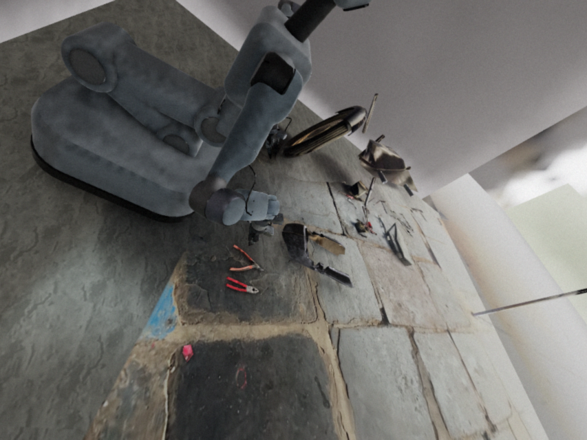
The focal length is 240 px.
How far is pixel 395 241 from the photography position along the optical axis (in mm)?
2351

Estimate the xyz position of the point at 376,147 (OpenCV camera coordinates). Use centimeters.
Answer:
(59.1, -52.5, 182.2)

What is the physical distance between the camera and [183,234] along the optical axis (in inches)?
41.25

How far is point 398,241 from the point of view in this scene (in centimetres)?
234.3

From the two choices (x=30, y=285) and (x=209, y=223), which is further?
(x=209, y=223)

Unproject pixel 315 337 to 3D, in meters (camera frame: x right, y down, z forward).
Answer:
(0.106, 0.591, 1.242)

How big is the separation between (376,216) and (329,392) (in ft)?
5.687

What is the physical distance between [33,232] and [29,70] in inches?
30.47

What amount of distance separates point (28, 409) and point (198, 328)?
454 millimetres

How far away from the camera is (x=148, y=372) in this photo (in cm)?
73.7

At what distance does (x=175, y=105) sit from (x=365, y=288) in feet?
5.120

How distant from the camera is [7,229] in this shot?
26.69 inches

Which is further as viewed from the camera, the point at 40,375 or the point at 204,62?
the point at 204,62

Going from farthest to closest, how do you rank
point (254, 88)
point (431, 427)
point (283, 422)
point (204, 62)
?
point (204, 62) → point (431, 427) → point (283, 422) → point (254, 88)

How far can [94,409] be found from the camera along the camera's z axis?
0.623m

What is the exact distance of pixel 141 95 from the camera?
2.535 ft

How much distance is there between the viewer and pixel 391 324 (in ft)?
5.670
